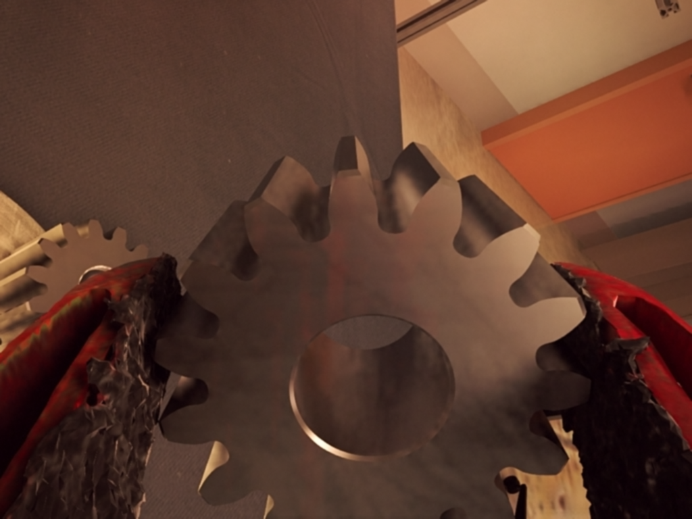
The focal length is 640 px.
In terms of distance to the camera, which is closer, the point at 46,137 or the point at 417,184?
the point at 417,184

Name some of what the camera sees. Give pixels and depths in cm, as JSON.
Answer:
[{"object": "gear", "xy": [451, 389], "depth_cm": 6.1}]

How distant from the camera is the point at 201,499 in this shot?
0.214 m

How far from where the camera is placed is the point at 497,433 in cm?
6.2

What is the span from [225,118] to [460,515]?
0.461 metres

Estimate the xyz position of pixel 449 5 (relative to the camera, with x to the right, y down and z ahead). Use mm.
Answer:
(209, -512, 1292)

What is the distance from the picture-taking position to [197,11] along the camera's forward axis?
0.948 ft

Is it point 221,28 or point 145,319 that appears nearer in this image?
point 145,319

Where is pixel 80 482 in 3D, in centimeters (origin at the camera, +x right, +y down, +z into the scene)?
(-1.9, 1.6, 4.5)

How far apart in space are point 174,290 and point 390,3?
455 millimetres

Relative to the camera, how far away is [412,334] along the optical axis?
3.30 inches

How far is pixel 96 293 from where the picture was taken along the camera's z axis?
65 mm

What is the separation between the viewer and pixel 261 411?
62 millimetres

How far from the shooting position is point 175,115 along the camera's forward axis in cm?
25.8

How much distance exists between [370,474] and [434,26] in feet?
4.502

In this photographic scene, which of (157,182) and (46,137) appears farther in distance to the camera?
(157,182)

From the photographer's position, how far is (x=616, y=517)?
0.182ft

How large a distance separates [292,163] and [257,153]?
22.2 cm
